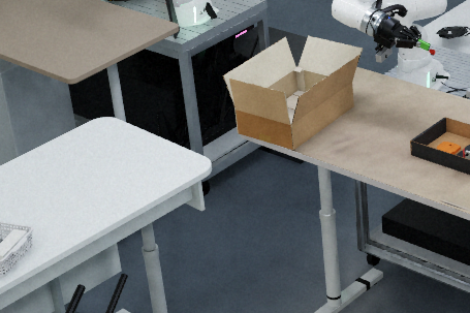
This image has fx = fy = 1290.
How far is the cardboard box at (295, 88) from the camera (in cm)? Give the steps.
Physical size ≈ 52.0 cm
Edge pixels: (236, 126), (362, 47)
Size in the image = √((362 - 236)² + (126 - 47)²) = 149 px
Depth = focal length · physical size / size in the image = 1290 · 52.0 / 149 = 450.2 cm
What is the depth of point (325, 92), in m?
4.310
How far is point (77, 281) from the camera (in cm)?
481.2
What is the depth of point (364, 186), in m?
5.011
